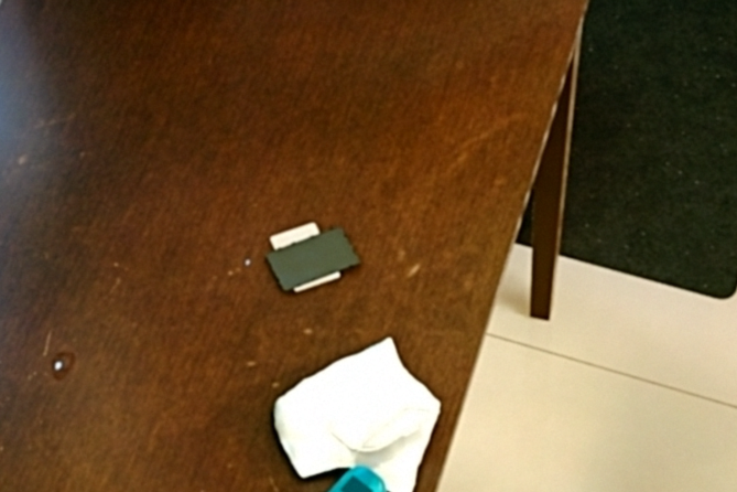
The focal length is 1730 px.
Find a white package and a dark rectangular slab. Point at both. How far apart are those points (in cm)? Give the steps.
White package: pixel (358, 389), depth ≈ 188.9 cm
Dark rectangular slab: pixel (335, 250), depth ≈ 202.6 cm
Offset across the image ≈ 16.8 cm
Depth offset = 202.6 - 188.9 = 13.7 cm
Straight-line distance = √(offset across the image² + depth offset²) = √(16.8² + 13.7²) = 21.7 cm
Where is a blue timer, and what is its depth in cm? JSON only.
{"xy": [364, 488], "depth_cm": 181.8}
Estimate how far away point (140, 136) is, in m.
2.14
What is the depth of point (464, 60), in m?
2.19
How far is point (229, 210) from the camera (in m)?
2.07
